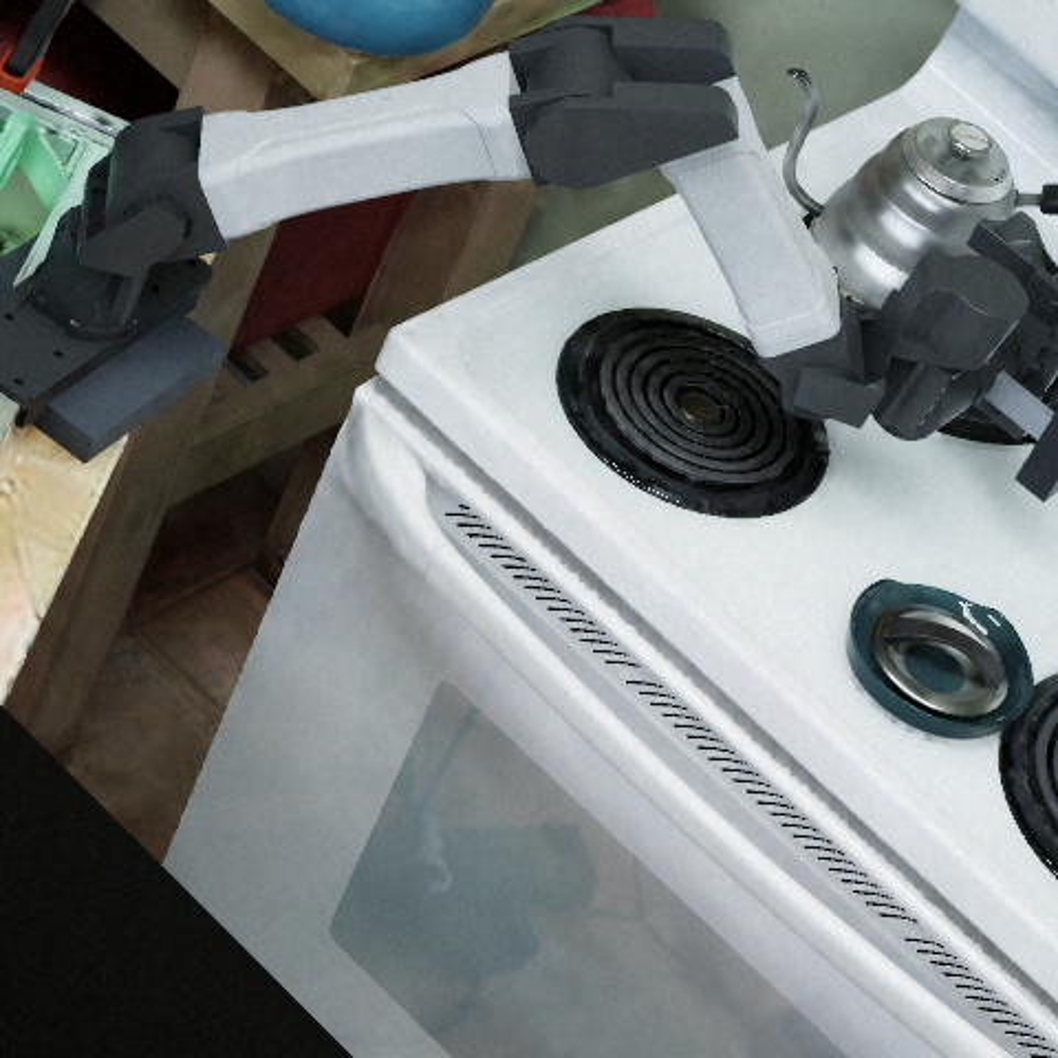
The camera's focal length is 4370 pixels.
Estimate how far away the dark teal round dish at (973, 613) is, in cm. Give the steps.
True span: about 12.8 cm
Opposite edges: (846, 626), (1030, 698)
Span in the image = sqrt((1030 - 846)^2 + (698 - 626)^2) = 198 px
Distance = focal length * true span / span in the image = 4370 * 12.8 / 198 = 282.5 cm
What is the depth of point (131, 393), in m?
2.718
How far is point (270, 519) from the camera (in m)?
3.994
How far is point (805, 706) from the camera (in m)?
2.723
